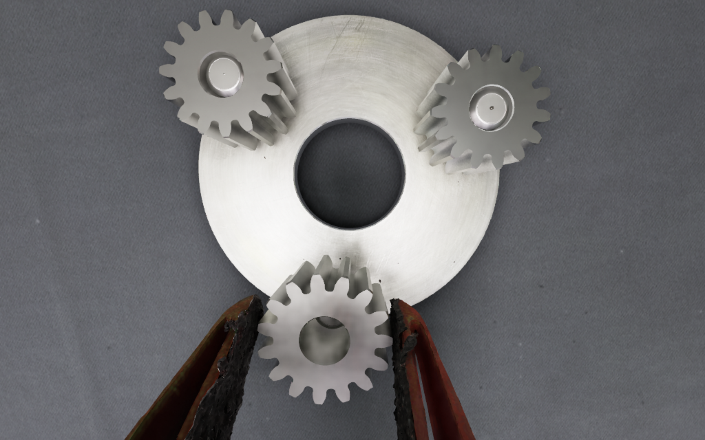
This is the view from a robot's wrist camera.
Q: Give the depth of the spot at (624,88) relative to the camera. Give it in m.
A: 0.12 m or so.
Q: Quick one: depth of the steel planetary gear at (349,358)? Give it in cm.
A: That's 8 cm.
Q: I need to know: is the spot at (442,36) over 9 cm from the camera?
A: Yep
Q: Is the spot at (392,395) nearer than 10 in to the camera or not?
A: Yep
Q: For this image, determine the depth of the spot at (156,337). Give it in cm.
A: Maybe 13 cm.
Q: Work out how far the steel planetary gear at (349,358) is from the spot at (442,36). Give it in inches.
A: About 6 in, straight-line.
